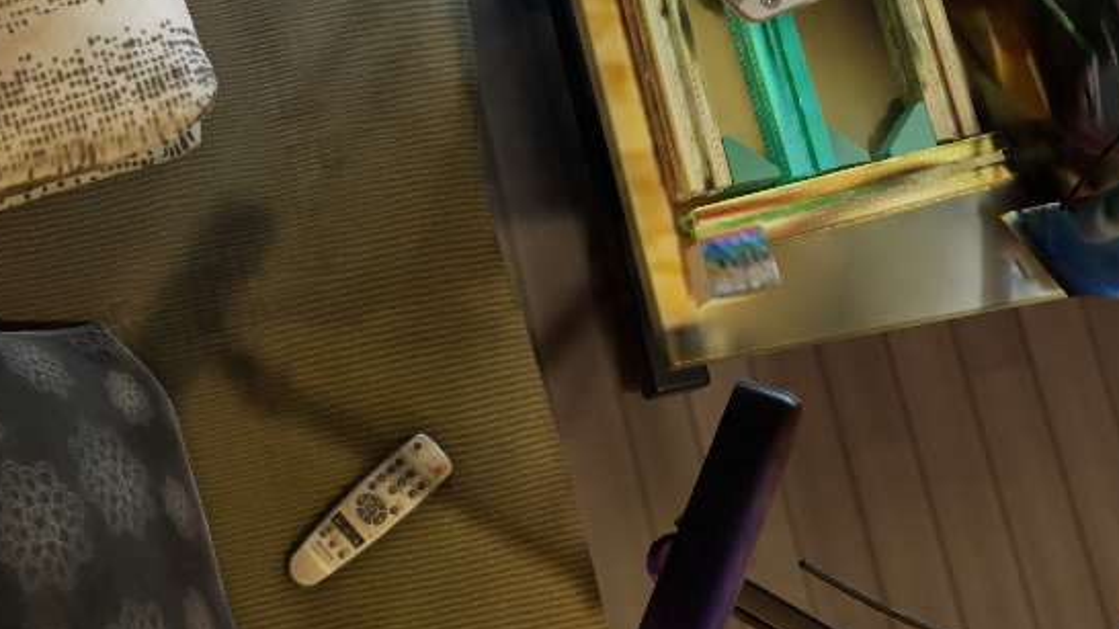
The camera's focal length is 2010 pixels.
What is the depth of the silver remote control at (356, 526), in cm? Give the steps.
True size ≈ 16.9 cm
Edges: (298, 585), (438, 445)
Size in pixels = √((438 - 298)² + (585 - 445)²) = 198 px
Distance from the camera = focal length × true size / size in pixels = 2010 × 16.9 / 198 = 171.6 cm
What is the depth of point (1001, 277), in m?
1.544
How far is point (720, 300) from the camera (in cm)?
148.9
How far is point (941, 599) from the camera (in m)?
2.269
